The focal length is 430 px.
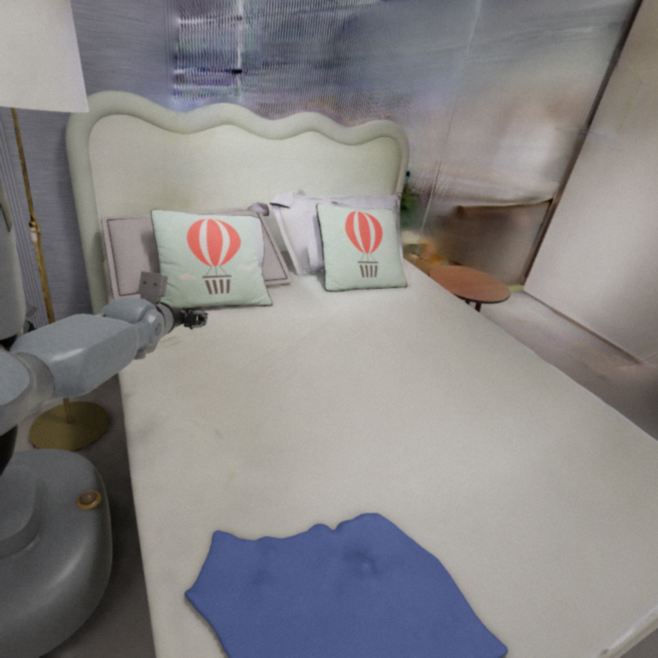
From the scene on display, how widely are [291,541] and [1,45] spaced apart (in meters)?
1.332

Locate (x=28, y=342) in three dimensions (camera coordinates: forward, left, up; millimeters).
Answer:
(536, 371, -16)

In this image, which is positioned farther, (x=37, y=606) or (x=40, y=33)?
(x=40, y=33)

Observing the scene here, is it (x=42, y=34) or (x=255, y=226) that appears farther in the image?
(x=255, y=226)

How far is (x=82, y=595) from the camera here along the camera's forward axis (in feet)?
3.532

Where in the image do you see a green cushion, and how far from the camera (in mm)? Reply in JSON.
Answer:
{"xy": [224, 270], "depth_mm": 1692}

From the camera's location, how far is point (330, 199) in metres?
2.214

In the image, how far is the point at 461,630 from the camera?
811 mm

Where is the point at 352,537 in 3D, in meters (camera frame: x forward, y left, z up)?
(0.932, -0.051, -0.447)

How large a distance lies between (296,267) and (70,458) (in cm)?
119.1

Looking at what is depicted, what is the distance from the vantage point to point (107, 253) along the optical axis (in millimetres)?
1744

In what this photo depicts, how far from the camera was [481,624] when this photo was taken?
0.825 metres

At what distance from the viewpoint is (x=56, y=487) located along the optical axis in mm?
1227

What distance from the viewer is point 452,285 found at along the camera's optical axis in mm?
2511

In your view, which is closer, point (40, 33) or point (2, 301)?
point (2, 301)

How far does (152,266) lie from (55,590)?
111.7cm

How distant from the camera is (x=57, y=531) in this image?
3.679 feet

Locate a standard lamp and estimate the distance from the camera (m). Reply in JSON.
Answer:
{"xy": [34, 27], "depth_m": 1.069}

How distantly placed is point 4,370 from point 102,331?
0.181m
